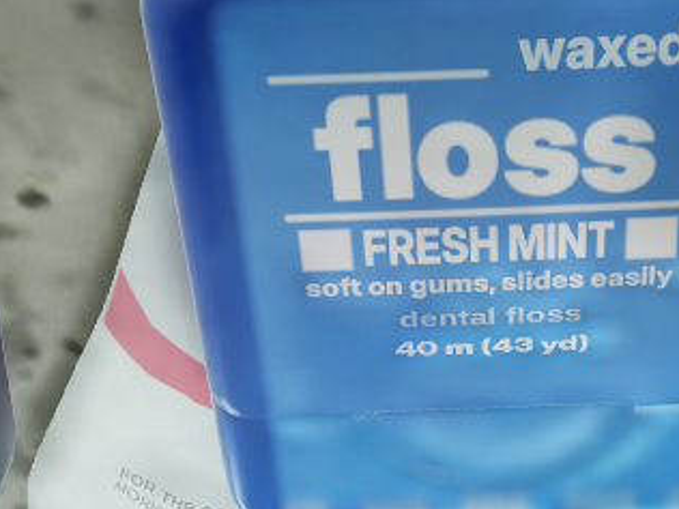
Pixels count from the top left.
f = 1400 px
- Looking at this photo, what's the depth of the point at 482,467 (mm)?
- 102 mm or so.
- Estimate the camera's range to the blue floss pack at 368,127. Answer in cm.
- Depth: 8.4 cm.
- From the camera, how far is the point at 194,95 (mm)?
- About 84 mm from the camera.
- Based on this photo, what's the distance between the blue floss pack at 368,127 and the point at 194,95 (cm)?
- ~1.0 cm
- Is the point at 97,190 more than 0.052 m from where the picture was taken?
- yes
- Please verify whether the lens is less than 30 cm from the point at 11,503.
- yes
